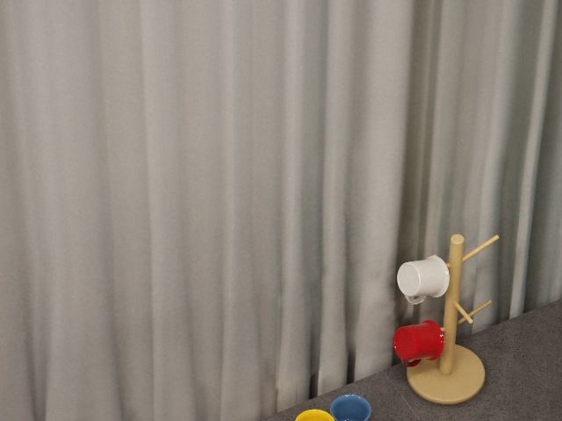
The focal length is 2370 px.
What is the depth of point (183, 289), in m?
4.161
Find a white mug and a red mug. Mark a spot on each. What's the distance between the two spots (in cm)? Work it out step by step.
White mug: at (433, 273), depth: about 429.6 cm
Red mug: at (419, 346), depth: about 440.6 cm
Gap in the image plane: about 13.9 cm
Depth gap = 440.6 - 429.6 = 11.0 cm
Straight-line distance = sqrt(gap in the image plane^2 + depth gap^2) = sqrt(13.9^2 + 11.0^2) = 17.7 cm
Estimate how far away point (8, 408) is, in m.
4.138
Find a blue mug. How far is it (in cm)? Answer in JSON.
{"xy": [351, 405], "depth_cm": 445.2}
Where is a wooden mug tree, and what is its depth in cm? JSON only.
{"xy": [439, 378], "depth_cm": 454.1}
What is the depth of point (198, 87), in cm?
384.3
